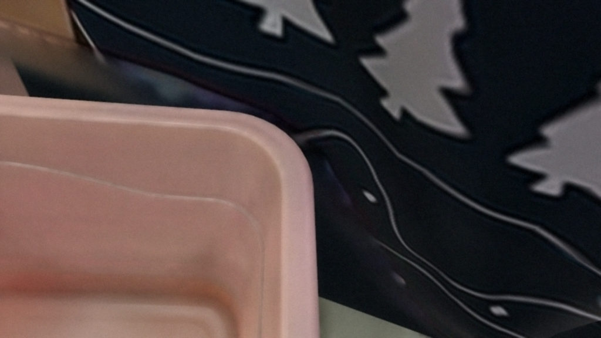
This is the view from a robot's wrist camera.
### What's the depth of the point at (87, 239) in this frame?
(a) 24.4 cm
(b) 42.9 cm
(a) 24.4 cm

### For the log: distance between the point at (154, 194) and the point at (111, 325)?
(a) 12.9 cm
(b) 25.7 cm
(a) 12.9 cm

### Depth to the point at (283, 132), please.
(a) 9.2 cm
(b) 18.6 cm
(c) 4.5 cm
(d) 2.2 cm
(b) 18.6 cm

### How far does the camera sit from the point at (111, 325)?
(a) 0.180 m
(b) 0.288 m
(b) 0.288 m

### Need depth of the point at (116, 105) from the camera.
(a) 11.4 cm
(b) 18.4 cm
(b) 18.4 cm

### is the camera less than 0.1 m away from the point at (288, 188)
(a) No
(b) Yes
(a) No

